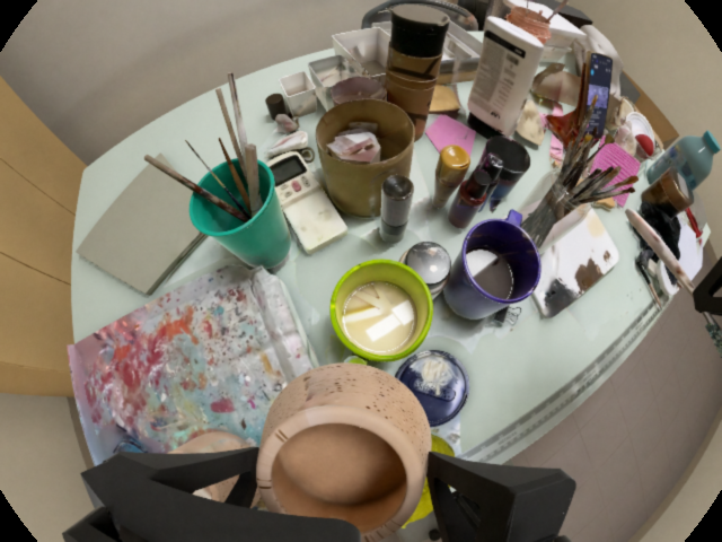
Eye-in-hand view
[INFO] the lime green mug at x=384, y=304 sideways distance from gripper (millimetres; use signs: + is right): 32
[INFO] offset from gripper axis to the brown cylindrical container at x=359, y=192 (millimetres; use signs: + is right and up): (7, 196)
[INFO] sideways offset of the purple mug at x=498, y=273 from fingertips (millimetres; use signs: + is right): 161
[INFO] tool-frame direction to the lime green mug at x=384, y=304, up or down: up
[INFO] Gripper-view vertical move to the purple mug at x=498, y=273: up
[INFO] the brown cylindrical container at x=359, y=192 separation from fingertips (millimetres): 271
